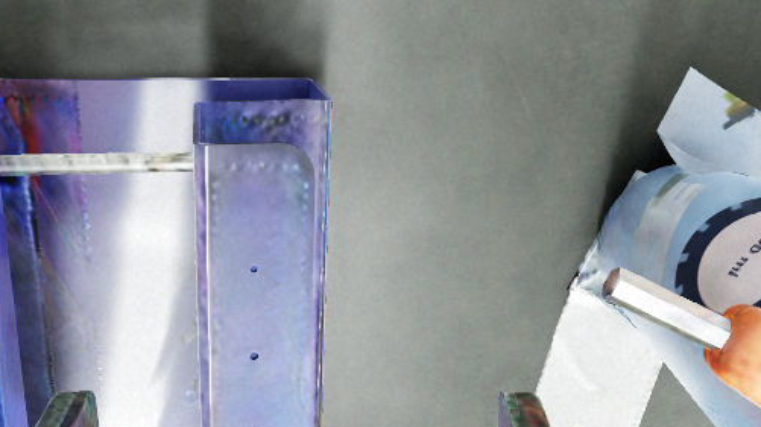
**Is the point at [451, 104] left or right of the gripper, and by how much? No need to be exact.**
4 centimetres to the right

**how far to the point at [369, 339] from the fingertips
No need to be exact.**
Approximately 14 centimetres

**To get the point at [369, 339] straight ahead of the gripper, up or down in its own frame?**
Down

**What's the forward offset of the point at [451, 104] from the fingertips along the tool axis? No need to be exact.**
Approximately 14 centimetres

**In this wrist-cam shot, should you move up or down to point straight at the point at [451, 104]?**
Up

